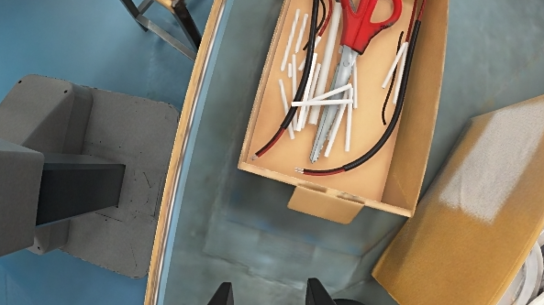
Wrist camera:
<question>How much up or down, in tool terms, separates the jaws' aim from the red scissors at (353, 39)? Reply in plain English.</question>
<answer>The vertical component of the red scissors at (353, 39)'s offset from the gripper axis, in the wrist image, is 61 millimeters up.</answer>
<question>Within 50 millimeters, is the end effector aimed at the open brown cardboard box at (443, 288)? Reply YES or NO.</question>
<answer>NO</answer>
<question>State whether the red scissors at (353, 39) appears left or right of the gripper. Reply in plain English.</question>
<answer>From the hand's current position, the red scissors at (353, 39) are to the right.</answer>
<question>Operator check: the small brown cardboard tray at (401, 151) left or right of TCP? Reply in plain English.</question>
<answer>The lateral correction needed for the small brown cardboard tray at (401, 151) is to the right.</answer>
<question>Give the lateral move that would center the gripper on the wire at (314, 26). Reply in plain English.</question>
<answer>Measured sideways from the fingers, the position of the wire at (314, 26) is 39 millimeters to the right.</answer>
